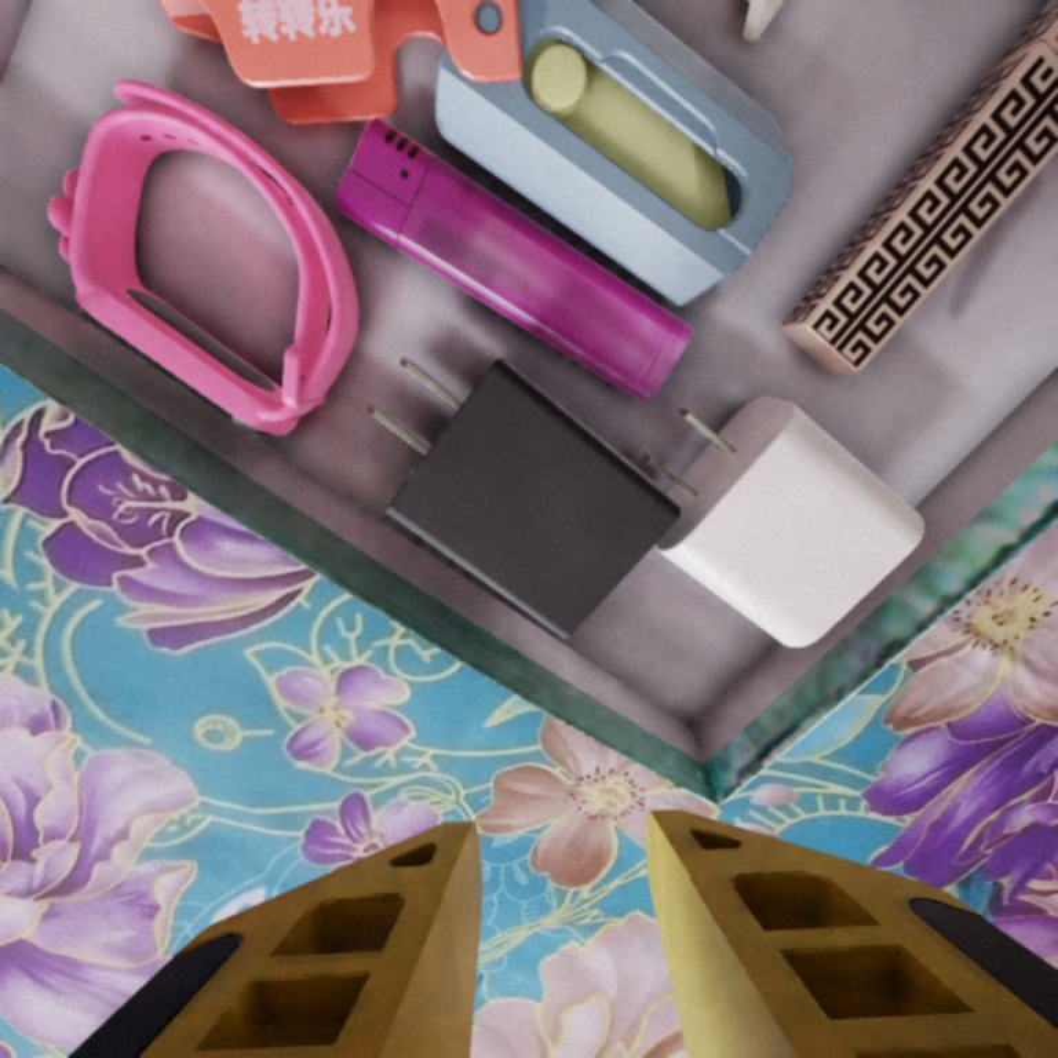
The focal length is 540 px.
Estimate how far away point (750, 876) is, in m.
0.061
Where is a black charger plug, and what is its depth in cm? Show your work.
Position in the image: (467, 496)
Edges: (445, 553), (565, 407)
Size in the image = √((565 - 445)² + (553 - 407)²) = 189 px
Real size ≈ 4.0 cm
Distance = focal length × real size / size in the image = 540 × 4.0 / 189 = 11.4 cm
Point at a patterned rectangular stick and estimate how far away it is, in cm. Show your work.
Position in the image: (908, 247)
Edges: (915, 162), (990, 225)
Size in the image = √((990 - 915)² + (225 - 162)²) = 98 px
Real size ≈ 2.1 cm
Distance = focal length × real size / size in the image = 540 × 2.1 / 98 = 11.6 cm
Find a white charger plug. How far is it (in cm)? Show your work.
Position in the image: (756, 496)
Edges: (700, 454), (863, 597)
Size in the image = √((863 - 700)² + (597 - 454)²) = 217 px
Real size ≈ 4.9 cm
Distance = focal length × real size / size in the image = 540 × 4.9 / 217 = 12.2 cm
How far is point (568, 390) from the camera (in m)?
0.134
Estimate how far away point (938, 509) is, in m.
0.138
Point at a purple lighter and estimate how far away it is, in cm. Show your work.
Position in the image: (558, 288)
Edges: (351, 159), (669, 372)
Size in the image = √((669 - 351)² + (372 - 159)²) = 383 px
Real size ≈ 8.0 cm
Distance = focal length × real size / size in the image = 540 × 8.0 / 383 = 11.3 cm
